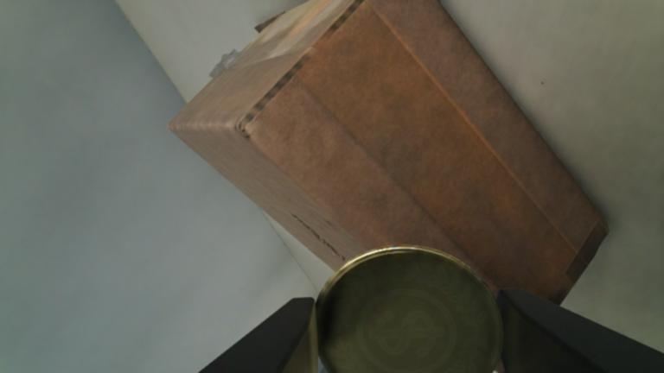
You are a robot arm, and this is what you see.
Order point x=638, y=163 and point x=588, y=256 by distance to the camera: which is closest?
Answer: point x=638, y=163
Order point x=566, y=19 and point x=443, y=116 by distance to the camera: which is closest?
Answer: point x=566, y=19
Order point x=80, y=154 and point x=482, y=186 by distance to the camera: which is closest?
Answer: point x=482, y=186
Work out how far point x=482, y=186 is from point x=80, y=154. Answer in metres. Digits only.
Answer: 0.553
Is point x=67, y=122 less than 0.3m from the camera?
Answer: no
